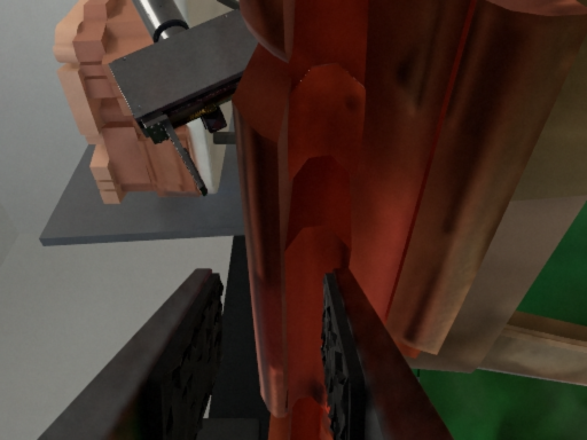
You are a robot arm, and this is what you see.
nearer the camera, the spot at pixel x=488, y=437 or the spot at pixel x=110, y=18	the spot at pixel x=488, y=437
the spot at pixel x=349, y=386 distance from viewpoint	6.4 cm
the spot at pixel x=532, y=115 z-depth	11.3 cm
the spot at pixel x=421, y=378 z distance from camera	52.5 cm
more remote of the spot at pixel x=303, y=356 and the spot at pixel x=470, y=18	the spot at pixel x=303, y=356
